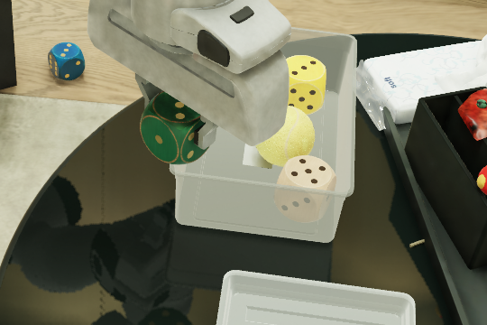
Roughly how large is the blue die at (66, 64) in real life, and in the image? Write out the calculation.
True size ≈ 6.7 cm
Opposite edges: (61, 42), (71, 80)
Size in the image = √((71 - 61)² + (80 - 42)²) = 39 px
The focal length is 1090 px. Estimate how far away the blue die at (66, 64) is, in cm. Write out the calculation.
Distance from the camera = focal length · true size / size in the image = 1090 · 6.7 / 39 = 187.3 cm
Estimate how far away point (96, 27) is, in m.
0.940
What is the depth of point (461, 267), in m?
1.067
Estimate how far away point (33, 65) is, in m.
1.914
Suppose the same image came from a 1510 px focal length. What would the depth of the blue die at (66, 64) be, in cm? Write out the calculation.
Distance from the camera = focal length · true size / size in the image = 1510 · 6.7 / 39 = 259.4 cm
